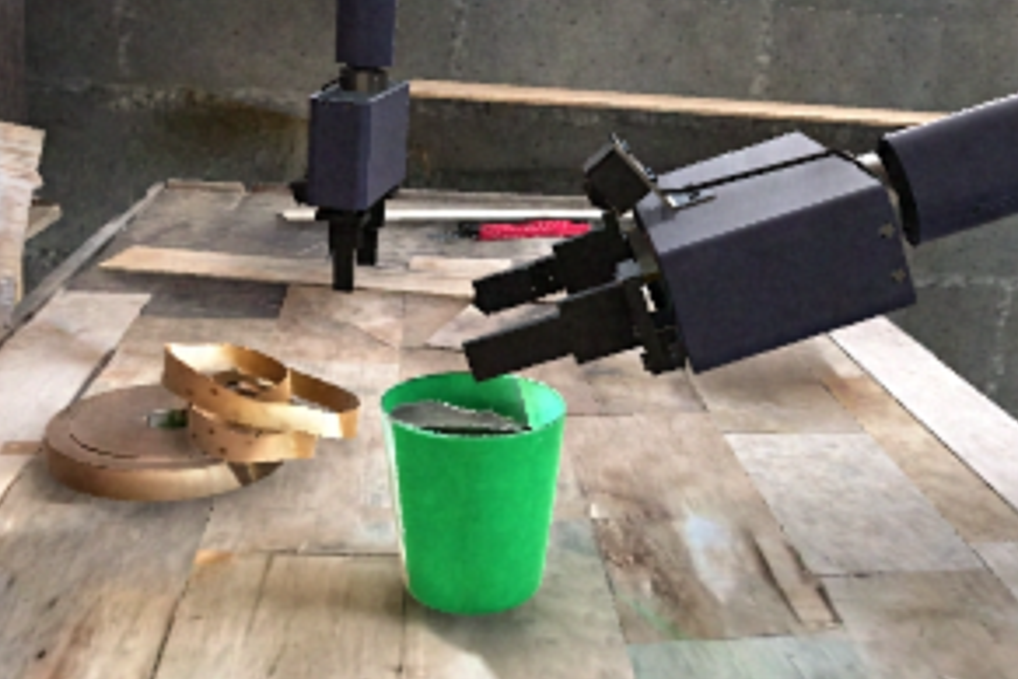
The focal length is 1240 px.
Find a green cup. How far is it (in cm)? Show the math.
Position in the image: (467, 512)
Edge pixels: (391, 493), (556, 493)
Size in pixels = 556 − 391 = 165 px
True size ≈ 7.1 cm
Distance from the camera = focal length × true size ÷ size in pixels = 1240 × 7.1 ÷ 165 = 53.4 cm
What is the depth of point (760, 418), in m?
0.791
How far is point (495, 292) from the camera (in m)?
0.544
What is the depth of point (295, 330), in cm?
89.4
